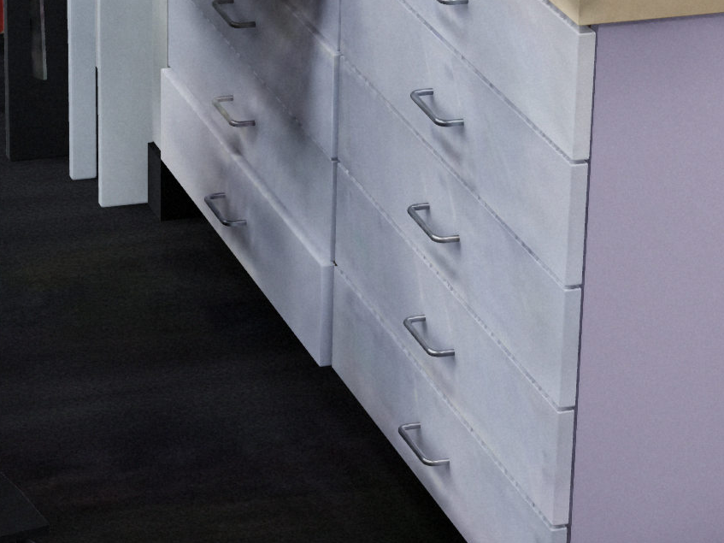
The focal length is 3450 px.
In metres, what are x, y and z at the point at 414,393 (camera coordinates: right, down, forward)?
(0.064, 0.148, 4.170)

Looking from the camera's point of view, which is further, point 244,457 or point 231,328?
point 231,328

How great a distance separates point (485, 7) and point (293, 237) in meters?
0.81

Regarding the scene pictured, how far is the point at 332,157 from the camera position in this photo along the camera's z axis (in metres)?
4.37

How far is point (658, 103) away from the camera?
3.61 meters

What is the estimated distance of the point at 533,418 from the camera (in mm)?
3791

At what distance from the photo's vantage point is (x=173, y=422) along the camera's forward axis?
15.073ft

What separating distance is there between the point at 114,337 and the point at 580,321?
129.0cm

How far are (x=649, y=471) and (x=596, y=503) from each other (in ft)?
0.22

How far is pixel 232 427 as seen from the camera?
458.4 centimetres

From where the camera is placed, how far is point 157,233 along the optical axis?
204.19 inches

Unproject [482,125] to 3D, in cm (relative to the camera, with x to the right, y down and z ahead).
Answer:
(13.4, -16.3, 384.8)

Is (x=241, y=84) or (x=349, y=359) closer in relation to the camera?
(x=349, y=359)

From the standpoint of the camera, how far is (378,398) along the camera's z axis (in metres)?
4.31

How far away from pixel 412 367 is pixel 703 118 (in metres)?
0.67

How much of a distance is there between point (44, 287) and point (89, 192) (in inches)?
14.50

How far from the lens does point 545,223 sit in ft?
12.12

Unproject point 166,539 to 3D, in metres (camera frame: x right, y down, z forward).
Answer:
(-0.243, 0.332, 4.289)

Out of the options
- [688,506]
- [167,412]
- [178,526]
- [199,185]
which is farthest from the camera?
[199,185]

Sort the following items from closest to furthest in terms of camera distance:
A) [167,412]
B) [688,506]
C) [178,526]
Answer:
1. [688,506]
2. [178,526]
3. [167,412]

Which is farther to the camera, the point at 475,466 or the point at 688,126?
the point at 475,466

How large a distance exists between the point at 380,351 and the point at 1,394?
0.64m

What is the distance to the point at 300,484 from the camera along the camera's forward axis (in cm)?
443.5
